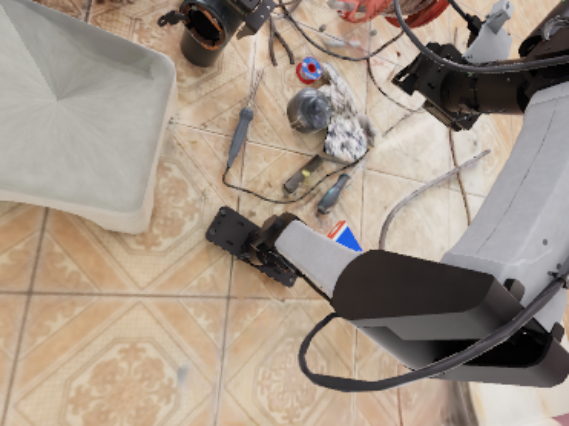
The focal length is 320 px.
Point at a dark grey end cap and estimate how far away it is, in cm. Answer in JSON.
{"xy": [316, 109], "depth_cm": 65.5}
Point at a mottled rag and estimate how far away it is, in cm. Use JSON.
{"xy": [344, 140], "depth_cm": 72.0}
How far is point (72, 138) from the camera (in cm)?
38.0
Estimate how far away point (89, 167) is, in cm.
38.4
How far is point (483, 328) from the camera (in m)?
0.180
